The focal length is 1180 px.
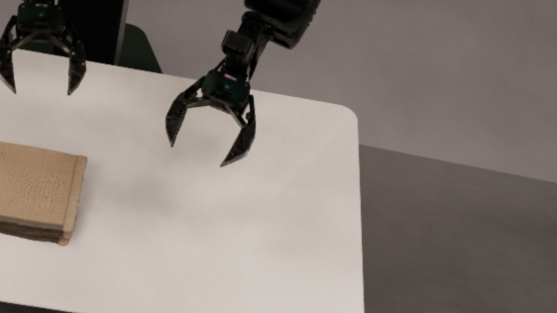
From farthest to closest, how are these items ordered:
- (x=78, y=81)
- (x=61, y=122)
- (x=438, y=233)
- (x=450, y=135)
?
(x=450, y=135), (x=438, y=233), (x=61, y=122), (x=78, y=81)

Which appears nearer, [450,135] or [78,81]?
[78,81]

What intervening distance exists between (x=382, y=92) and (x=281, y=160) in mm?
1471

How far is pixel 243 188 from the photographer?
213.1cm

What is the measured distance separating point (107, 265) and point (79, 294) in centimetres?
7.7

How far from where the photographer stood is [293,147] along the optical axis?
7.332 feet

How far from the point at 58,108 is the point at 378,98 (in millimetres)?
1598

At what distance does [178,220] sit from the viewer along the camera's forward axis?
2.045 meters

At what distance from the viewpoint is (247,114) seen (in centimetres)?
202.7

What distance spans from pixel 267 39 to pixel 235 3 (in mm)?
1717

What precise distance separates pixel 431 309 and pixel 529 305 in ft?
0.932

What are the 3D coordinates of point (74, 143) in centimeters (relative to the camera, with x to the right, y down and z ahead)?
(-36.9, -2.4, 212.0)

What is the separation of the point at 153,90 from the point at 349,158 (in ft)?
1.308

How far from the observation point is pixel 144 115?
2.208 m

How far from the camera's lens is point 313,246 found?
207.1cm

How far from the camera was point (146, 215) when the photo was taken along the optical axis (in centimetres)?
203.7

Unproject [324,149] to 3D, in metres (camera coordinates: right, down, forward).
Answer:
(0.088, -0.014, 2.249)

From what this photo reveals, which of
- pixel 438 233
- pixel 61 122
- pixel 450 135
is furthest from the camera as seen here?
pixel 450 135

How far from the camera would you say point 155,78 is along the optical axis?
2.286m

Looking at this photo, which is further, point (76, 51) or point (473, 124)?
point (473, 124)

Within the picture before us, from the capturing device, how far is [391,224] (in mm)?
3255

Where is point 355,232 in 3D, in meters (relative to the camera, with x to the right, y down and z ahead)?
(0.138, 0.136, 2.115)

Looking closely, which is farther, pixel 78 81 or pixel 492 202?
pixel 492 202
